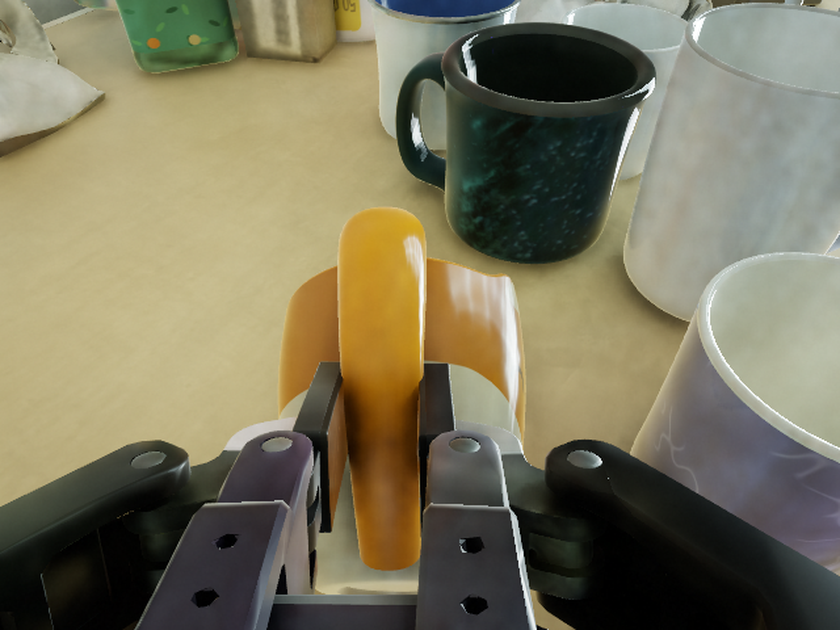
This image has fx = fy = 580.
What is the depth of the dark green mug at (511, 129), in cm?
31.2
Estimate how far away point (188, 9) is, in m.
0.461
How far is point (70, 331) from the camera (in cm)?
28.2
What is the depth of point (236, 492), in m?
0.084
